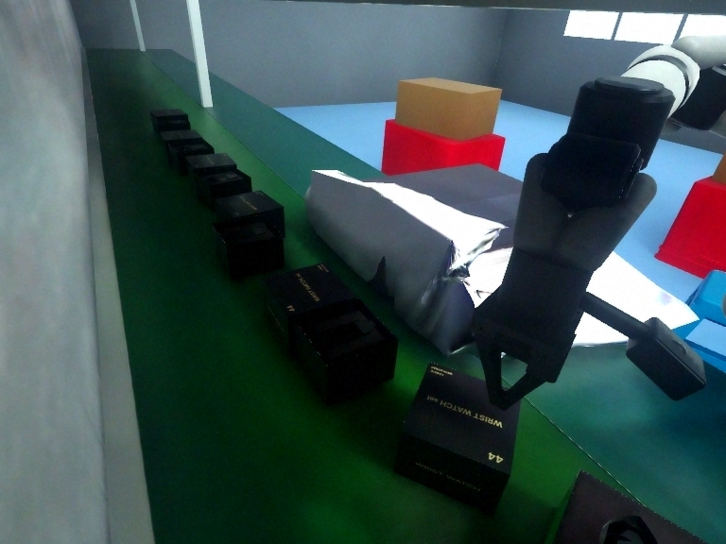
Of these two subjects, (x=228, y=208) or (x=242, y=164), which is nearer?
(x=228, y=208)

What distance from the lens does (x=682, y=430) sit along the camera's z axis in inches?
18.40

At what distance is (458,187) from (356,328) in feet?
1.475

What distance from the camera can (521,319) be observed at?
295mm

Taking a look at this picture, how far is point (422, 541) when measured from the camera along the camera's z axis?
1.163 feet

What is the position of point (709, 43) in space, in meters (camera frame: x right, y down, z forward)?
(0.355, -0.234, 0.420)

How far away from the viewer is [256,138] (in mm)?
1401

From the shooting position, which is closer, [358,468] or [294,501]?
[294,501]

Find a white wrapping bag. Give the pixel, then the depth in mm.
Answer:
(381,213), 593 mm

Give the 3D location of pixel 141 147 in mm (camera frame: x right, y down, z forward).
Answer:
(-675, -379, 1248)

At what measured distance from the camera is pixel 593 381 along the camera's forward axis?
525 mm

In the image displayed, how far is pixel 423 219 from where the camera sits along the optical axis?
0.529 metres

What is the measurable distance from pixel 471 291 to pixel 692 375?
24.9 cm

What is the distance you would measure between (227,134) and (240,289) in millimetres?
963

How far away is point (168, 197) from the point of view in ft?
3.094

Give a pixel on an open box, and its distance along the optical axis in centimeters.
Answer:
(359,368), 46.3 centimeters

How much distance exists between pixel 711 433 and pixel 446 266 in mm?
352

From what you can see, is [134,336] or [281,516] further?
[134,336]

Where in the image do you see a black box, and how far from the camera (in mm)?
(443,443), 361 mm

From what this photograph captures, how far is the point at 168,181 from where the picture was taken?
40.41 inches
